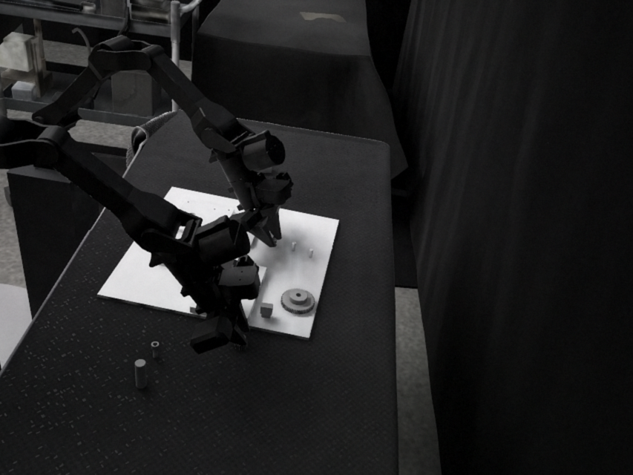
In camera coordinates, the large grey gear at (300, 299) has a depth of 1.19 metres.
The straight-line distance between the large grey gear at (300, 299) and the surface at (197, 415) is 0.29 metres.
In camera coordinates, the surface at (152, 411) has a depth of 0.99 metres.
Looking through the camera, the surface at (379, 126) is about 2.51 metres away.
From the look of it, the surface at (133, 373) is 1.04 metres from the camera.
